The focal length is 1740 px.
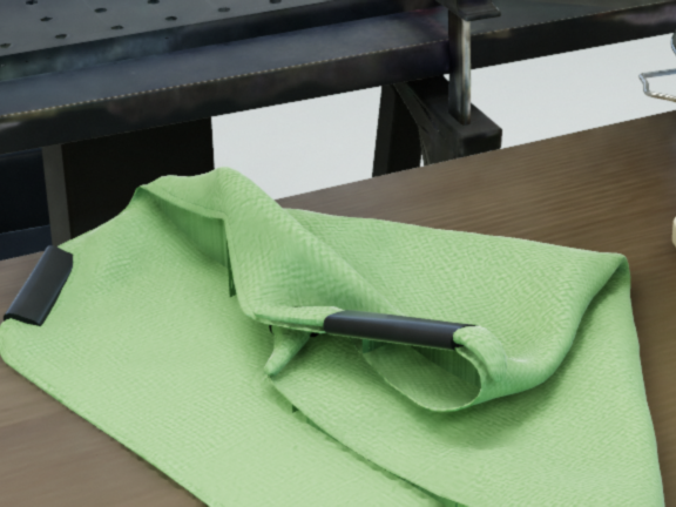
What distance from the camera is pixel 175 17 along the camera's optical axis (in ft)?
2.583

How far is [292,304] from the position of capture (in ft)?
1.816

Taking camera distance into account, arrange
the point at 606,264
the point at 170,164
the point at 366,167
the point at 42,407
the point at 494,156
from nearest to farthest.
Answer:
the point at 42,407 → the point at 606,264 → the point at 494,156 → the point at 170,164 → the point at 366,167

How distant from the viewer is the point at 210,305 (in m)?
0.585

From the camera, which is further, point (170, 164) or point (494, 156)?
point (170, 164)

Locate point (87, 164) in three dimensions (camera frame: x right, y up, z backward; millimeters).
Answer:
(-119, 42, -826)

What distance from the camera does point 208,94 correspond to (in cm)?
75.1

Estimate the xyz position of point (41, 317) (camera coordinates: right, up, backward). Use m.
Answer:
(-0.097, -0.021, -0.573)

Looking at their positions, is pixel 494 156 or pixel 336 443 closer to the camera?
pixel 336 443

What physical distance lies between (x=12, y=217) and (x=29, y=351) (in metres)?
1.137

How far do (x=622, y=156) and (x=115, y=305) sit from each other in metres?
0.222

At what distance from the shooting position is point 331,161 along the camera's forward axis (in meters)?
2.497

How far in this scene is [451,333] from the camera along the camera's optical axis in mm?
504

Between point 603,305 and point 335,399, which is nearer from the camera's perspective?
point 335,399

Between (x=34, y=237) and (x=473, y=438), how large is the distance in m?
1.168

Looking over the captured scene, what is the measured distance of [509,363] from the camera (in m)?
0.508

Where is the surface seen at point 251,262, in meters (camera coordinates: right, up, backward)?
(-0.028, -0.003, -0.564)

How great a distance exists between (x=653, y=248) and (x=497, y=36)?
0.208 meters

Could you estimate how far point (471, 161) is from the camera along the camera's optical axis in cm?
68.8

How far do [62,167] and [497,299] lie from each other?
1.059 feet

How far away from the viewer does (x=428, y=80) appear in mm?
831

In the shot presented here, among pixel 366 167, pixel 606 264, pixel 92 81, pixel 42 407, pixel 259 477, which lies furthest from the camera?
pixel 366 167

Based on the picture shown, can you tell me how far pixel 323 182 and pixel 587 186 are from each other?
1.771 meters
